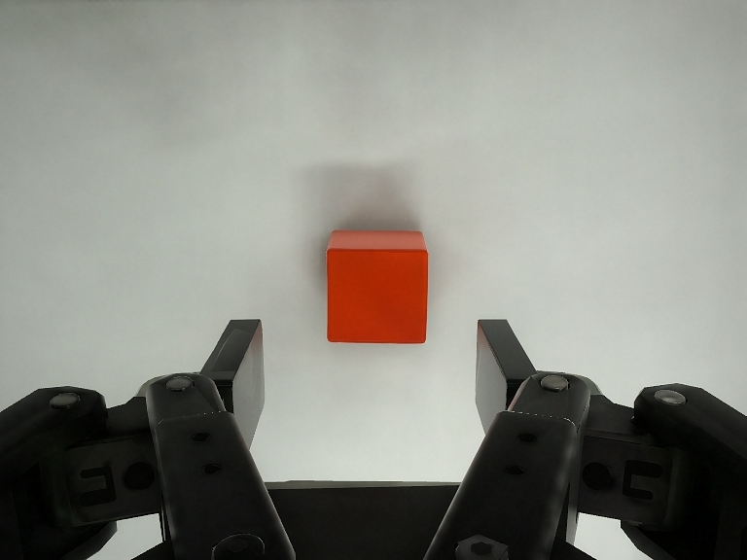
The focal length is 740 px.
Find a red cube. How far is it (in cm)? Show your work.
Position in the image: (388, 275)
Edge pixels: (326, 287), (427, 287)
Size in the image = 427 - 326 = 101 px
Actual size ≈ 2.9 cm
Depth = focal length · actual size / size in the image = 740 · 2.9 / 101 = 21.2 cm
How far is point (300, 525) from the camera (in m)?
0.094
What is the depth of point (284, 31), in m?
0.227
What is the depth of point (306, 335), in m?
0.253
